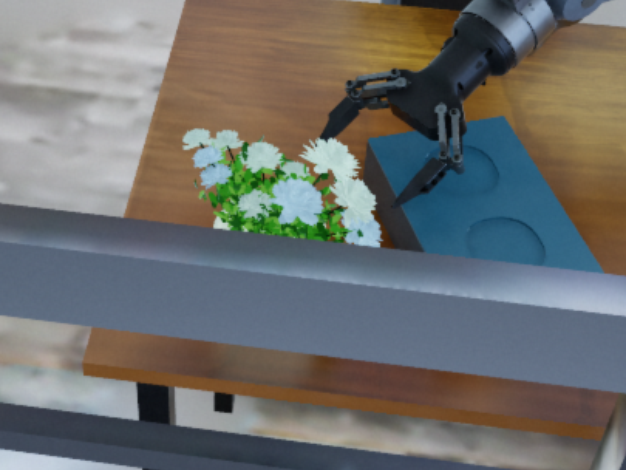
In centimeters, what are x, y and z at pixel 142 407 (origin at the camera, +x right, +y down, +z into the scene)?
(-16.1, 16.3, 115.4)

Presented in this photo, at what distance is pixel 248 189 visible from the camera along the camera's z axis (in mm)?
1082

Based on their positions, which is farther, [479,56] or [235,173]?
[479,56]

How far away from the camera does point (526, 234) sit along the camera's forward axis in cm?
115.9

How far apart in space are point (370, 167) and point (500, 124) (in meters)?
0.141

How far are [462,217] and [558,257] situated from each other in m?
0.096

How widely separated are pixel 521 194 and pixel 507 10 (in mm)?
175

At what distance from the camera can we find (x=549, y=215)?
1174 millimetres

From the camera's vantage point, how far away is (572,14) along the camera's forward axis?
1.197 metres

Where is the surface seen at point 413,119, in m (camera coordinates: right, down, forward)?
(0.094, -0.108, 1.163)

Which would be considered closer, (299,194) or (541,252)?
(299,194)

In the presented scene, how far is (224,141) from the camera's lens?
3.633ft

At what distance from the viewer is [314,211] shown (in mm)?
1063

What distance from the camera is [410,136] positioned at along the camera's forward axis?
1.242 meters

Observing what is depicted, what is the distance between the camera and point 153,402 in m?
1.147

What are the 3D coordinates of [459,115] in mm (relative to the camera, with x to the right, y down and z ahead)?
(136, -111, 1145)

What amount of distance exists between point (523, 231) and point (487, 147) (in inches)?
4.52

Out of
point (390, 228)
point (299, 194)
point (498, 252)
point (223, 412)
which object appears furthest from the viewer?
point (223, 412)

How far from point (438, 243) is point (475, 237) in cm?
3.8

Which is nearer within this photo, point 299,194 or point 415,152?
point 299,194

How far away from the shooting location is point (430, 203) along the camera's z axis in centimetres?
117.6

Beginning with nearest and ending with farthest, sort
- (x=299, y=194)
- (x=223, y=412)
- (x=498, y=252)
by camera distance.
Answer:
(x=299, y=194) → (x=498, y=252) → (x=223, y=412)

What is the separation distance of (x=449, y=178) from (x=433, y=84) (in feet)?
0.317
